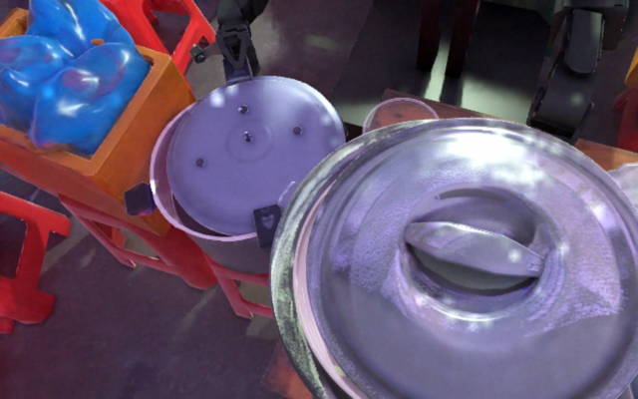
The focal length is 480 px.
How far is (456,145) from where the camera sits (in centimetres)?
48.4

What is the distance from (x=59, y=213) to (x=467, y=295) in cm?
172.7

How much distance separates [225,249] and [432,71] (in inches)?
38.59

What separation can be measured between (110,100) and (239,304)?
72.9 cm

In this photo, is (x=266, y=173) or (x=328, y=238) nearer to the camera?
(x=328, y=238)

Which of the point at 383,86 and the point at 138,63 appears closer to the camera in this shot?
the point at 138,63

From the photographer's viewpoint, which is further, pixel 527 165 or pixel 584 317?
pixel 527 165

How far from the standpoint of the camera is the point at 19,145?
3.043ft

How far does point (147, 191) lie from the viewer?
3.097 feet

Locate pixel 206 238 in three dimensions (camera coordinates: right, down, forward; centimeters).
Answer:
(-20.5, 7.2, 87.3)

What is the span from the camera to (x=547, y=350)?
38.5 cm

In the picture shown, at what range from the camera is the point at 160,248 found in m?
1.346

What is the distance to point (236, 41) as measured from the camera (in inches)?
39.10

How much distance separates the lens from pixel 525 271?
0.408 m

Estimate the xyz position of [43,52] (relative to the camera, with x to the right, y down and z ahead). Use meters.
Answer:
(-0.553, -0.295, 0.961)

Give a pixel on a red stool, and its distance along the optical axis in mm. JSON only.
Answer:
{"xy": [24, 300], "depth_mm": 1542}

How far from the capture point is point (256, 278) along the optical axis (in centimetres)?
113.9

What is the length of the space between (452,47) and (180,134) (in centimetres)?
88.2
